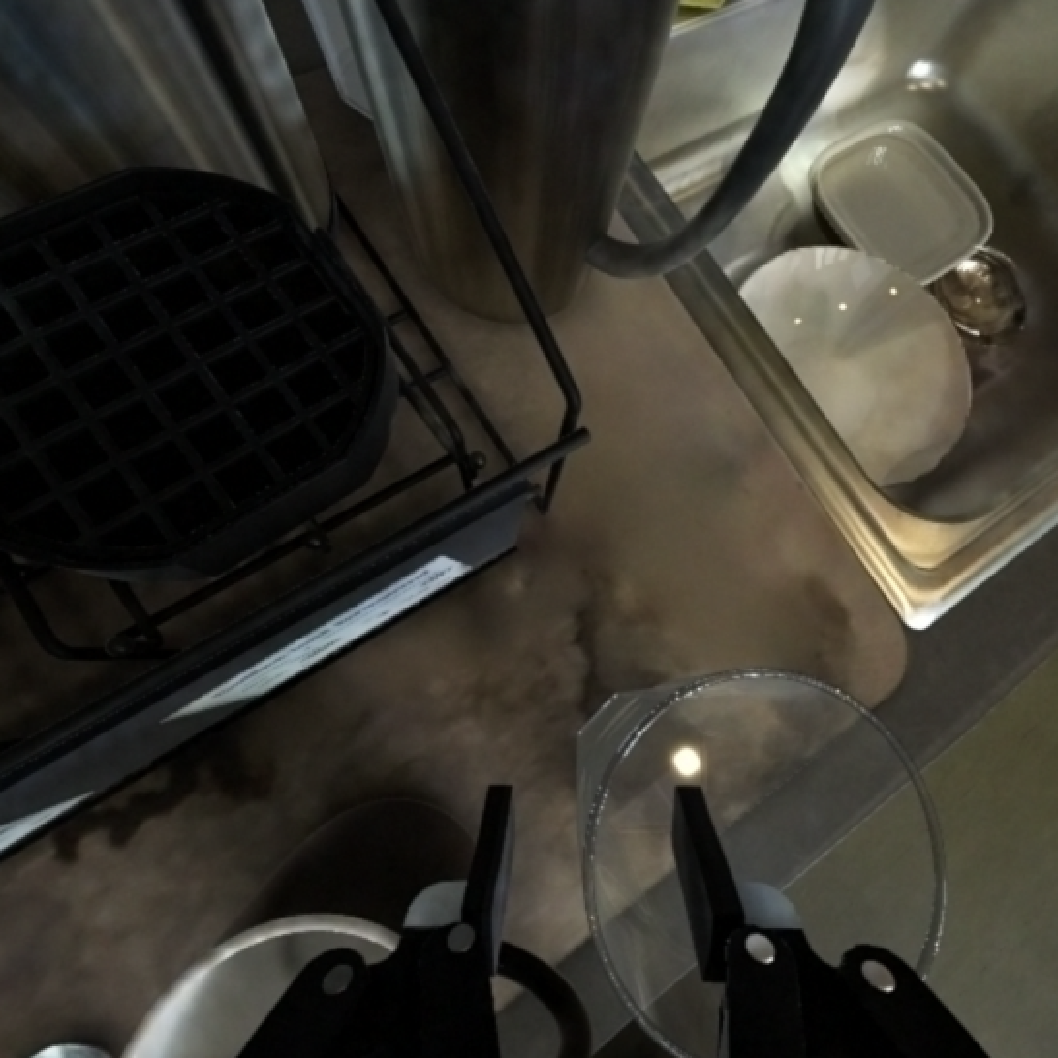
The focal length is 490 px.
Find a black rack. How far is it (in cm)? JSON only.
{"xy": [347, 611], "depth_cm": 14.9}
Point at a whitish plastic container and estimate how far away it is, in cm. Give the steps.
Position in the image: (859, 186)
Endpoints: (843, 137), (955, 265)
Apparent span = √((955 - 843)² + (265 - 137)²) = 170 px
Physical span ≈ 15.6 cm
Depth = focal length × physical span / apparent span = 490 × 15.6 / 170 = 45.0 cm
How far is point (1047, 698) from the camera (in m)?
1.23
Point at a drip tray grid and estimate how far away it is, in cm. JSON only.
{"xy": [35, 450], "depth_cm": 11.9}
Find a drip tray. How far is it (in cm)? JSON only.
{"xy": [270, 518], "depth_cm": 12.5}
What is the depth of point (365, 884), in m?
0.14
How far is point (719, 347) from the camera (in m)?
0.28
